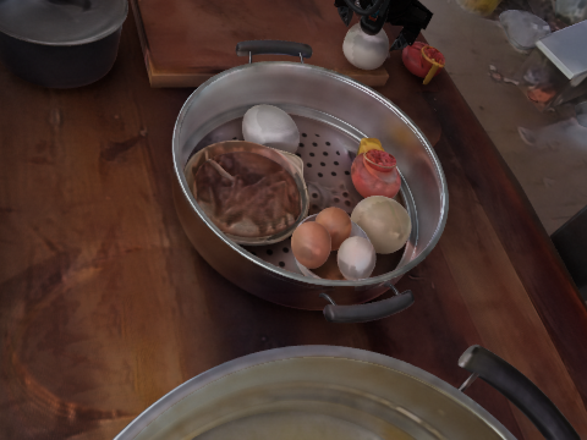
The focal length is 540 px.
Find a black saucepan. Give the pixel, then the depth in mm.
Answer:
(86, 71), 723 mm

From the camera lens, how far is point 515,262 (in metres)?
0.784

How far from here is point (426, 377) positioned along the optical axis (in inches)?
15.15

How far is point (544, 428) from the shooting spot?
15.38 inches

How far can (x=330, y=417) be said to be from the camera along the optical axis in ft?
1.498

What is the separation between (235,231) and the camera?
0.651m

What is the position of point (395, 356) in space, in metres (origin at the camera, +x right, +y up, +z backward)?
(0.123, -0.164, -0.645)

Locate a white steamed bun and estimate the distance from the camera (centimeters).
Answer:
(365, 47), 86.9 centimeters

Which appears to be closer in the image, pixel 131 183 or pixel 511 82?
pixel 131 183

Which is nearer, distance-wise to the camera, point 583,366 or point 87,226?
point 87,226

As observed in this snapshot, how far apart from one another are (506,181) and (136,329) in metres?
0.627

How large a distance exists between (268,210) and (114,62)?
1.114 feet

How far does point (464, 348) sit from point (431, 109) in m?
0.442

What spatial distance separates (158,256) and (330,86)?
1.170 ft

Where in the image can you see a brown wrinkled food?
(248, 183)

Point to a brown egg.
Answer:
(312, 236)

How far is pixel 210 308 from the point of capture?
24.28 inches

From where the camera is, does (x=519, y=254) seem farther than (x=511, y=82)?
No

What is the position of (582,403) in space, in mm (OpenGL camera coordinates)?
(367, -234, -677)

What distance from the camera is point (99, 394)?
53.5 cm

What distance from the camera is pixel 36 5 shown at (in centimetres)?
67.6
